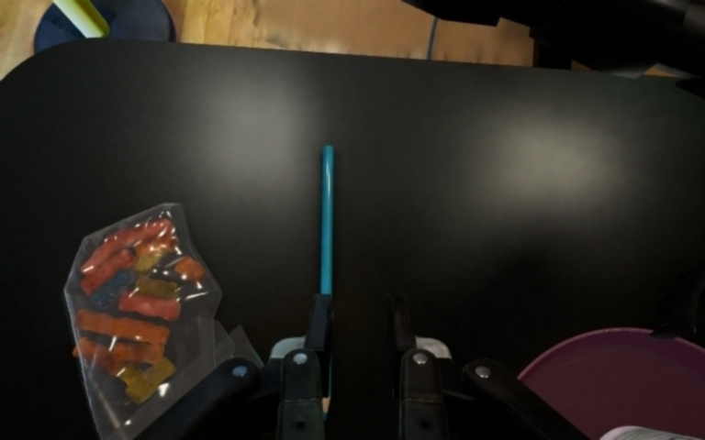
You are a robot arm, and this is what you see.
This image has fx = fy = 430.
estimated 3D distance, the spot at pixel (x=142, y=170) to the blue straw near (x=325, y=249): 13.7 centimetres
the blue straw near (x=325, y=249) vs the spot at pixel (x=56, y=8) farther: the spot at pixel (x=56, y=8)
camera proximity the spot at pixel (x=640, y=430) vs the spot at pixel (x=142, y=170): the spot at pixel (x=640, y=430)
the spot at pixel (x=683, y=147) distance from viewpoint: 30.3 centimetres
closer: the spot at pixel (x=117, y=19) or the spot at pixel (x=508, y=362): the spot at pixel (x=508, y=362)
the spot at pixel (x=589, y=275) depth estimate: 28.3 centimetres
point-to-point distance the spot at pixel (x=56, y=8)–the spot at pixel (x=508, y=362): 133.3 centimetres
